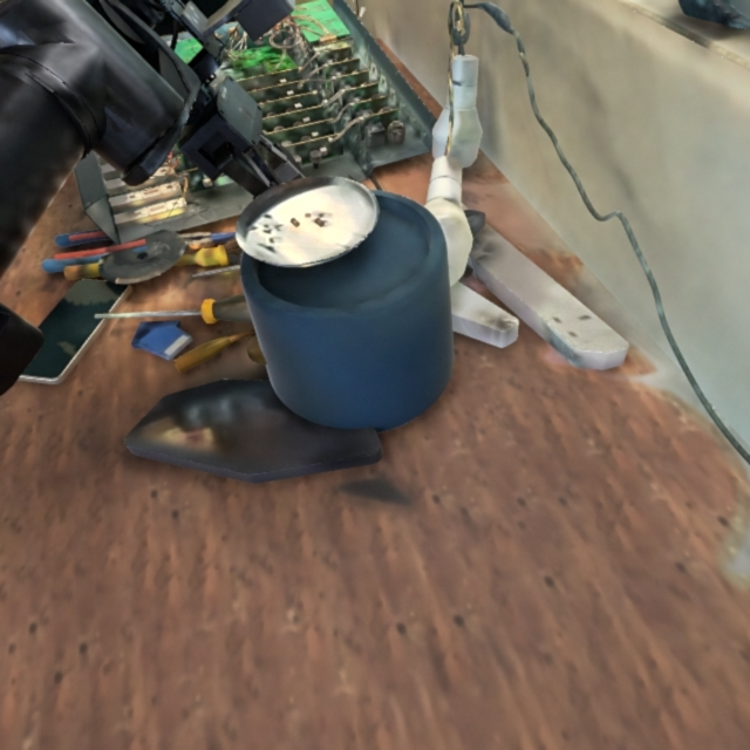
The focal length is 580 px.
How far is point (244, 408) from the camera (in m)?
0.525
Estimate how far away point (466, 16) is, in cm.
59.5
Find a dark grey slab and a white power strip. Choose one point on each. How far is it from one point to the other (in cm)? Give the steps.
Dark grey slab: pixel (236, 440), depth ~ 50.3 cm
White power strip: pixel (575, 327), depth ~ 53.4 cm
Offset across the image ~ 32.2 cm
Depth offset = 53.4 - 50.3 = 3.1 cm
Total distance = sqrt(offset across the image**2 + depth offset**2) = sqrt(32.2**2 + 3.1**2) = 32.3 cm
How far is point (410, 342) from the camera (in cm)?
44.6
